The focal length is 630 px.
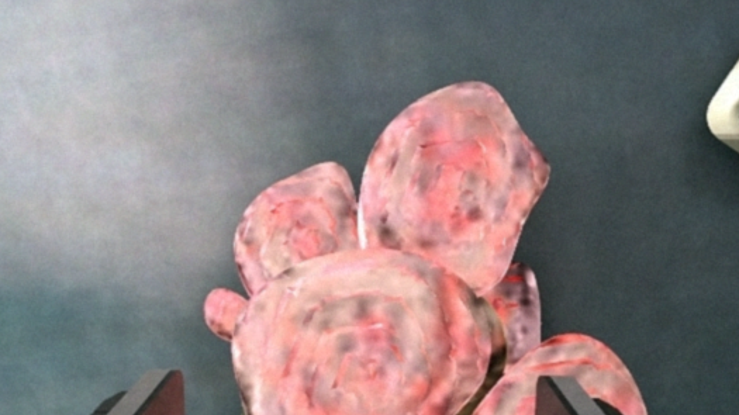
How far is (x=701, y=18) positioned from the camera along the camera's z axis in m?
0.238

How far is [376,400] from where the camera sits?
0.163 metres

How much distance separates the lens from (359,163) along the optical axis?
244mm

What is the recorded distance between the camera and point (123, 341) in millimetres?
252

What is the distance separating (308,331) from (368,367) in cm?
1.8

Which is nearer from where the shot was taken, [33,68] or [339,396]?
[339,396]

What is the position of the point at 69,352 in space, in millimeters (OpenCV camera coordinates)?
(-123, 59, 252)

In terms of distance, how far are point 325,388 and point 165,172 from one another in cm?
12.1

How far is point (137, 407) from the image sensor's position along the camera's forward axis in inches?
4.67

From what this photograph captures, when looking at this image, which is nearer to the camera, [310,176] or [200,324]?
[310,176]

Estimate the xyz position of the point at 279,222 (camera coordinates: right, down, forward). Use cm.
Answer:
(-3.0, 0.5, 20.5)

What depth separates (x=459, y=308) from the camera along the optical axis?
0.164 metres

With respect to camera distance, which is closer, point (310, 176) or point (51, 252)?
point (310, 176)

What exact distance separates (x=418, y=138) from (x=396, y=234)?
0.098 feet

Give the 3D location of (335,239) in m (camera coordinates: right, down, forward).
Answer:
(-0.011, 0.011, 0.204)

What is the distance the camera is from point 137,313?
250 millimetres

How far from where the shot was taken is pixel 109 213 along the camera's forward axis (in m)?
0.246

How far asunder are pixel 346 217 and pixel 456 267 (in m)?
0.039

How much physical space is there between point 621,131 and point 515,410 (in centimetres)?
11.7

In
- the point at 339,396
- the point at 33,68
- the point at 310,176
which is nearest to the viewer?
the point at 339,396

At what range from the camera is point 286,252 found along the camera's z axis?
8.09 inches

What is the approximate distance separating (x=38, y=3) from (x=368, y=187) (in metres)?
0.150

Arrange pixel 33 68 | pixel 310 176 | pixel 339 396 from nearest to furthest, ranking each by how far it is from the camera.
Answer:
pixel 339 396
pixel 310 176
pixel 33 68
